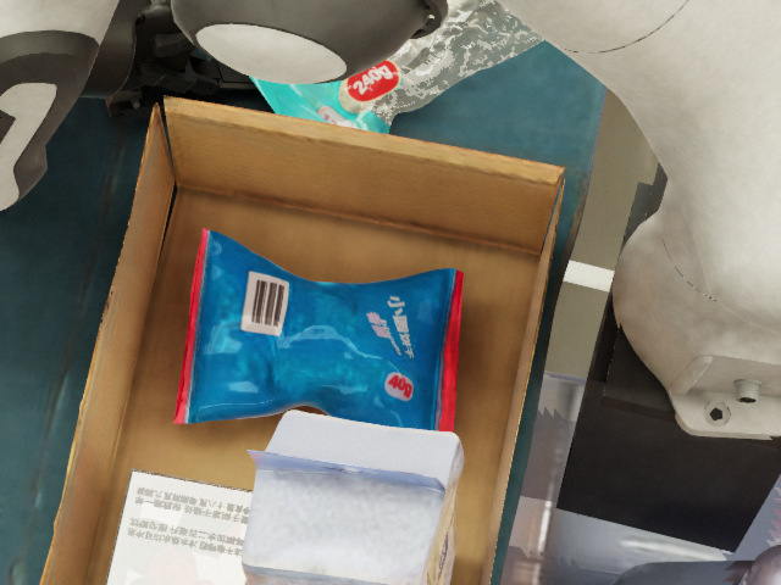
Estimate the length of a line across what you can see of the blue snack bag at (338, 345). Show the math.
True size ≈ 17.0 cm
Edges: (188, 325), (457, 361)
Size in pixels = sqrt((457 - 188)^2 + (361 - 325)^2) = 271 px
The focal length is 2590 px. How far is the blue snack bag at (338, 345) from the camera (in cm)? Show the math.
Distance = focal length * true size / size in pixels = 2590 * 17.0 / 271 = 162.5 cm
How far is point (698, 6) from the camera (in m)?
1.17
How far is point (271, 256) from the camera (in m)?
1.68
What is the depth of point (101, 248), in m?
1.68
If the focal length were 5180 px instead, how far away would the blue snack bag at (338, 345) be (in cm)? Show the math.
Distance = focal length * true size / size in pixels = 5180 * 17.0 / 271 = 324.9 cm
